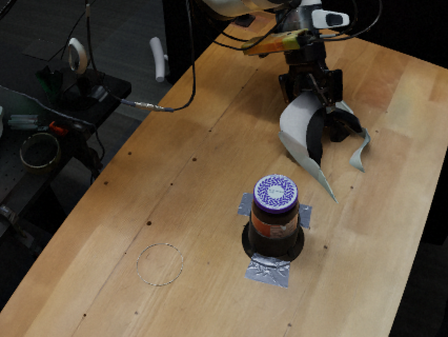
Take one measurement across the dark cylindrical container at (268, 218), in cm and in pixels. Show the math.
True span: about 7.0 cm
Edges: (251, 218), (297, 219)
Span in the image = sqrt((297 - 251)^2 + (219 - 218)^2) = 46 px
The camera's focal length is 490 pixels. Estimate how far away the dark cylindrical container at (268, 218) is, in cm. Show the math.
Distance from the camera = focal length * true span / span in the image = 490 * 7.0 / 46 = 74.6 cm
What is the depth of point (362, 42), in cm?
113.8
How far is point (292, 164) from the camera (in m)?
0.914
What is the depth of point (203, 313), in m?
0.746
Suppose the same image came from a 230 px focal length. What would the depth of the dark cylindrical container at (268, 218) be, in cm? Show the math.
Distance from the camera = focal length * true span / span in the image = 230 * 7.0 / 46 = 35.0 cm
